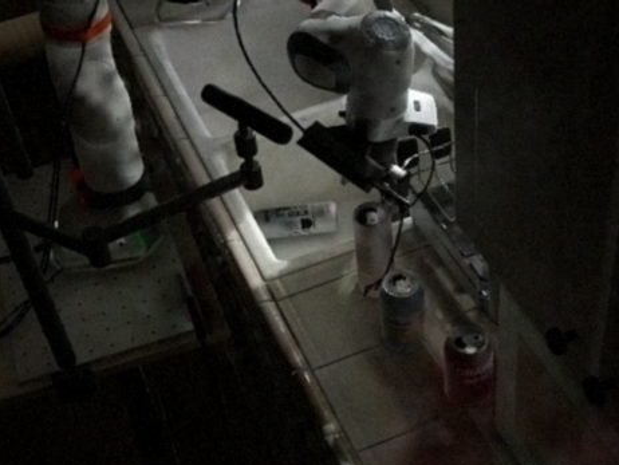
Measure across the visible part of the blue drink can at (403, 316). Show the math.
True span ≈ 6.6 cm
Opposite edges: (380, 318), (425, 315)
Span in the image = √((425 - 380)² + (318 - 315)²) = 45 px
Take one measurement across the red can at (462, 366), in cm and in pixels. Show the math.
True span ≈ 6.7 cm
Opposite edges: (443, 366), (493, 366)
Span in the image = 493 - 443 = 50 px
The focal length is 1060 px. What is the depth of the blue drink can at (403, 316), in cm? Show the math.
Depth = focal length × true span / span in the image = 1060 × 6.6 / 45 = 155.5 cm
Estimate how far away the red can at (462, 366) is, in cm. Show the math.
Depth = focal length × true span / span in the image = 1060 × 6.7 / 50 = 142.0 cm
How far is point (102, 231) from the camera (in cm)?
151.1
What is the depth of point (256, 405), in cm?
233.7
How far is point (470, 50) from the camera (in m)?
1.009
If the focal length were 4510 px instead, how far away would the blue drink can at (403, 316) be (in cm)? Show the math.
Depth = focal length × true span / span in the image = 4510 × 6.6 / 45 = 661.5 cm
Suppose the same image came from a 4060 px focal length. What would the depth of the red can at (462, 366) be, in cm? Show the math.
Depth = focal length × true span / span in the image = 4060 × 6.7 / 50 = 544.0 cm
